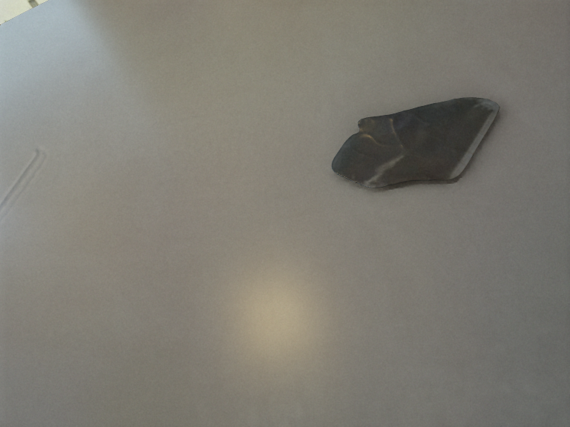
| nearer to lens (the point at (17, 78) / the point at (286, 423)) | The point at (286, 423) |
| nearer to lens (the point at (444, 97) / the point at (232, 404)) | The point at (232, 404) |
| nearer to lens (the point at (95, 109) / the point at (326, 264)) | The point at (326, 264) |
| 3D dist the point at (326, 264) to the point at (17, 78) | 259 millimeters |
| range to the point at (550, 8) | 173 millimeters |
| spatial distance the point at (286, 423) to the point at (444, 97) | 149 millimeters |
